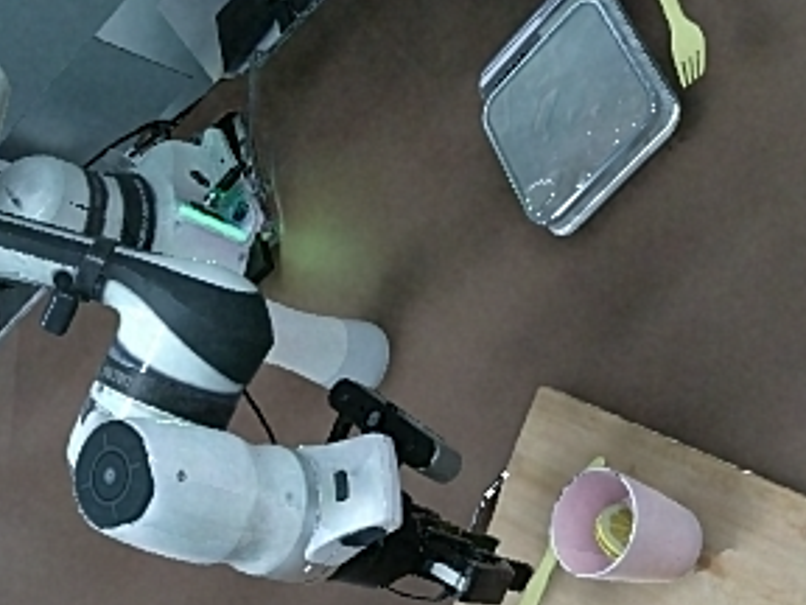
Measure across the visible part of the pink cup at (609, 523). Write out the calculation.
Real span ≈ 10.3 cm
Opposite edges: (551, 519), (702, 531)
Apparent span = sqrt((702 - 551)^2 + (531 - 519)^2) = 151 px
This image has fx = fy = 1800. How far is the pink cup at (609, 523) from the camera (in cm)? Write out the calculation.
Distance from the camera = focal length * real span / apparent span = 1800 * 10.3 / 151 = 122.8 cm
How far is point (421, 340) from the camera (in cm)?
156.1
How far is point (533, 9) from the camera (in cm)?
154.0
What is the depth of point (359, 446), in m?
1.179
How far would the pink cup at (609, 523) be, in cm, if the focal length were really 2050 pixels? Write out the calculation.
Distance from the camera = focal length * real span / apparent span = 2050 * 10.3 / 151 = 139.8 cm
